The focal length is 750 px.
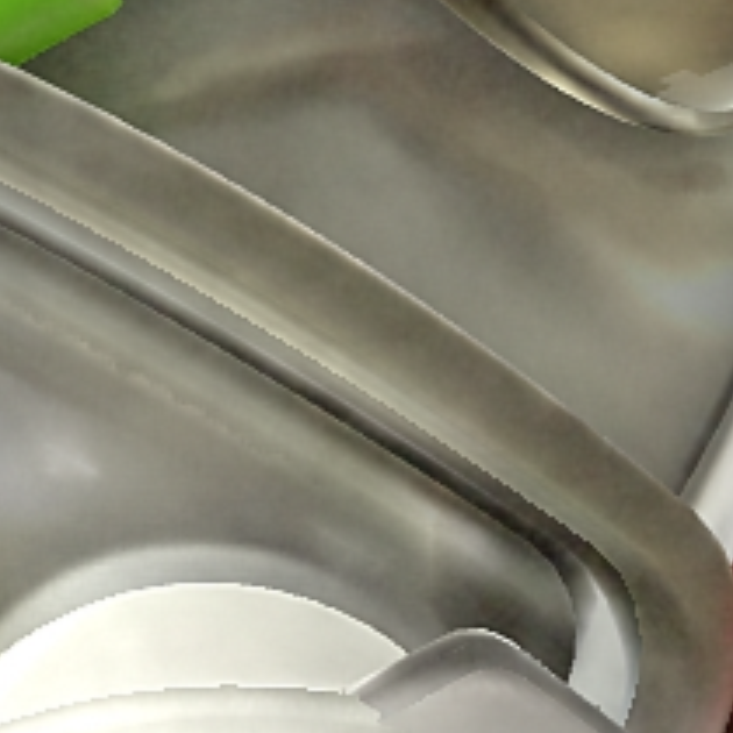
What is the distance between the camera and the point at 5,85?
9.0 cm

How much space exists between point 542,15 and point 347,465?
0.09 metres

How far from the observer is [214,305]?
11.4 centimetres

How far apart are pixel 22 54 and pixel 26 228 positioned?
1.22 inches

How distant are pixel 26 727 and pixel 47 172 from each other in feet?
0.23

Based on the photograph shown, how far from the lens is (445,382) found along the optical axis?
10.6 centimetres

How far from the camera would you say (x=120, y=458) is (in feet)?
0.41

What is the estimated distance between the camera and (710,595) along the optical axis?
0.12m

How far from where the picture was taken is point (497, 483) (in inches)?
4.97

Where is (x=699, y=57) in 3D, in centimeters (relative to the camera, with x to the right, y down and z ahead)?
(6.4, -6.1, 12.7)

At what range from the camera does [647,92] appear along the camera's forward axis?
0.14 m

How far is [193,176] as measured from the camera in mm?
97

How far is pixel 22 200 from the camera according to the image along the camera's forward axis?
10.7cm

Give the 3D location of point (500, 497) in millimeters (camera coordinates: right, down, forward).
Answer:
(24, 23, 131)

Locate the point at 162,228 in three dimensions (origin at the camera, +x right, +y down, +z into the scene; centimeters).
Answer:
(-2.7, -1.9, 9.6)
